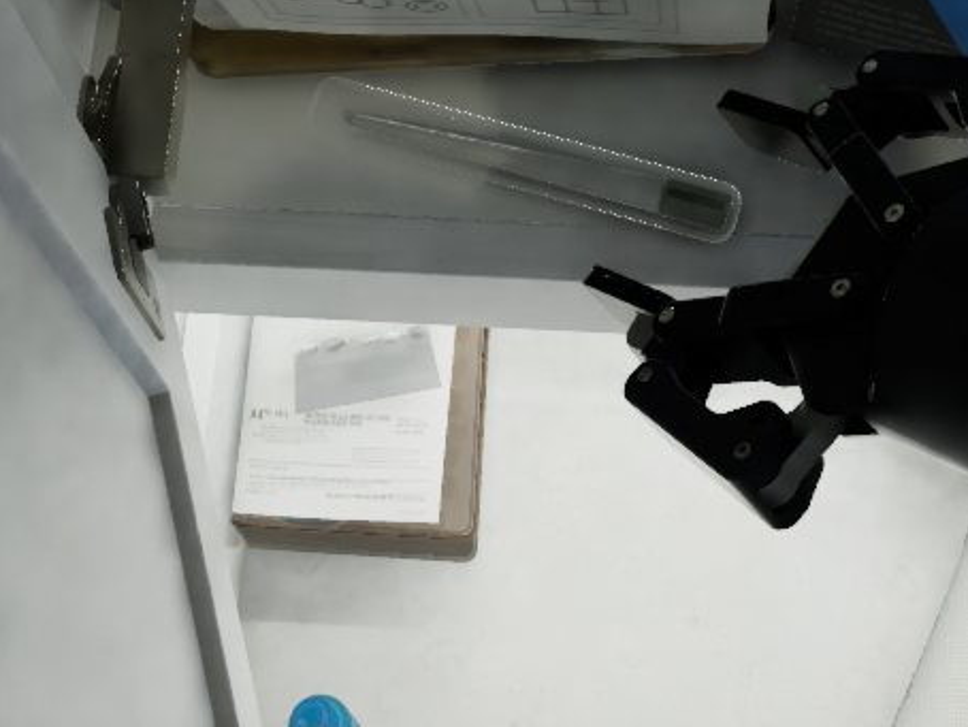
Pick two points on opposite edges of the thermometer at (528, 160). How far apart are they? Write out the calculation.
Physical size ≈ 14.0 cm
Edges: (311, 101), (737, 217)
Apparent size = sqrt((737 - 311)^2 + (217 - 101)^2) = 442 px
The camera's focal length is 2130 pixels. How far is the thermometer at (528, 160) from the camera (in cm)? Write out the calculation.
Distance = focal length * physical size / apparent size = 2130 * 14.0 / 442 = 67.5 cm
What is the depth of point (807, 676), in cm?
115.0
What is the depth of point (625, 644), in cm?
115.1
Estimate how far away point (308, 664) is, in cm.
113.9
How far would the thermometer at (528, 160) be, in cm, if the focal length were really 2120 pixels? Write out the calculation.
Distance = focal length * physical size / apparent size = 2120 * 14.0 / 442 = 67.1 cm
